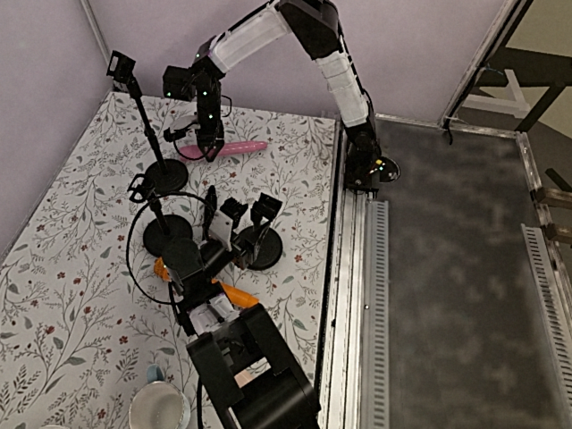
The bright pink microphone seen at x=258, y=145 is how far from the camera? Approximately 95.8 centimetres
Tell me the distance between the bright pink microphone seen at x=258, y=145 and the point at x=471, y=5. Approximately 58.2 centimetres
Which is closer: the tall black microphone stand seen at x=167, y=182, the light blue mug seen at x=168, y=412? The light blue mug
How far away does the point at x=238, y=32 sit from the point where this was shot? Approximately 67.1 centimetres
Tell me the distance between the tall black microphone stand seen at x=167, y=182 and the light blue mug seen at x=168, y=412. Approximately 51.1 centimetres
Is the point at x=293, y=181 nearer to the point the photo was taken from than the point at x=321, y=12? No
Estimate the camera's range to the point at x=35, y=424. Approximately 60.0 centimetres
